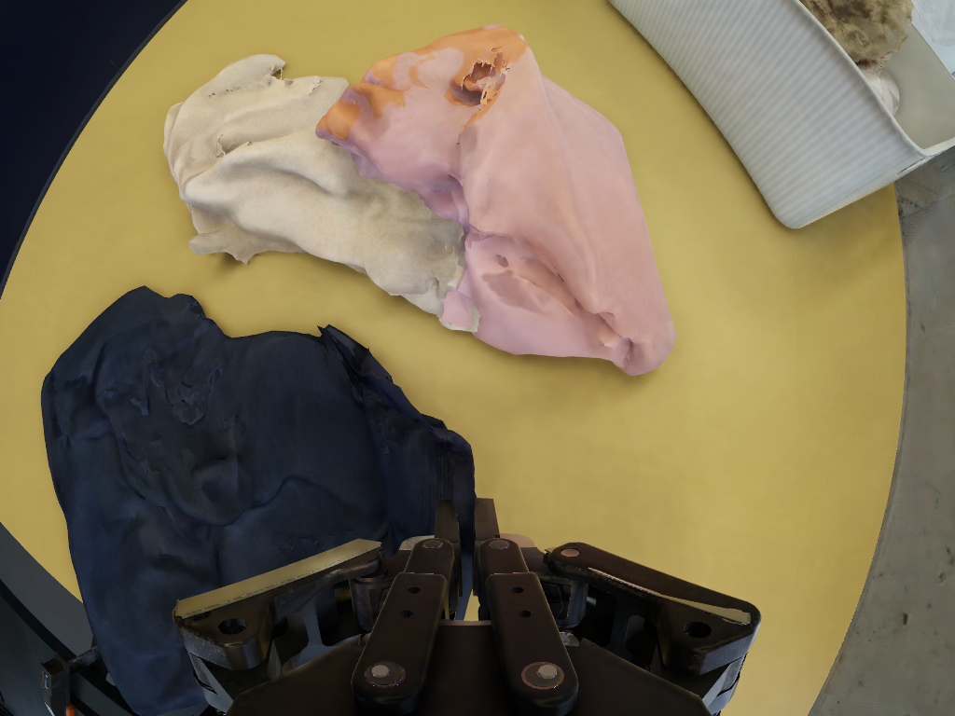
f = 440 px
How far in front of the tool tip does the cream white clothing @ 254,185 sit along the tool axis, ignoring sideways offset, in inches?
3.8 in.

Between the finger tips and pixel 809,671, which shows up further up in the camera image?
The finger tips.

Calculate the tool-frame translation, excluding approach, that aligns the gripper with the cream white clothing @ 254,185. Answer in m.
Left 0.142 m, then up 0.171 m.

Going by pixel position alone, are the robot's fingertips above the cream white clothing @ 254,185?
No.

